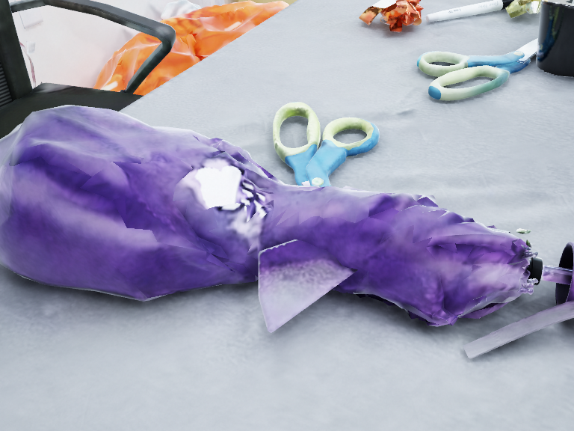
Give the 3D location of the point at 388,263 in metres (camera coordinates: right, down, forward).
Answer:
(0.051, 0.024, 0.292)

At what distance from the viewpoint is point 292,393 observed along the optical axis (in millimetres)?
279

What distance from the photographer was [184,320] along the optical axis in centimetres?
32.1

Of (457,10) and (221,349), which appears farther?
(457,10)

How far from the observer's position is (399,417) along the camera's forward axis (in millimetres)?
266

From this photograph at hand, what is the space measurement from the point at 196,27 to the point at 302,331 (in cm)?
168.3

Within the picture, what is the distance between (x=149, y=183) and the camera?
303 millimetres

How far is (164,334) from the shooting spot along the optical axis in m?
0.313

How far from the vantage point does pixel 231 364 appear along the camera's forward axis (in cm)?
29.5

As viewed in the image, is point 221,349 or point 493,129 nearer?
point 221,349

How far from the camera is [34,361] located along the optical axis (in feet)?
0.994

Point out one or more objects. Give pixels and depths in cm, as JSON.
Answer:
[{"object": "marker", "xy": [504, 4], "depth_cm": 66.7}, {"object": "scissors", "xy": [323, 159], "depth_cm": 42.3}, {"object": "red gift bow", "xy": [398, 13], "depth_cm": 61.3}]

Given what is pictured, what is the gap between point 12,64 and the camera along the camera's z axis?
1.134 meters

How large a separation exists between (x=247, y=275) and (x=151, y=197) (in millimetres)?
71

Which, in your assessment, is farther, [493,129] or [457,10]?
[457,10]

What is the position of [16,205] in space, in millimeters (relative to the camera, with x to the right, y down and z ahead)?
(-141, -5, 301)

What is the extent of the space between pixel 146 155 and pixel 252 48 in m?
0.352

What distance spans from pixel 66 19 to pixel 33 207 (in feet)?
5.794
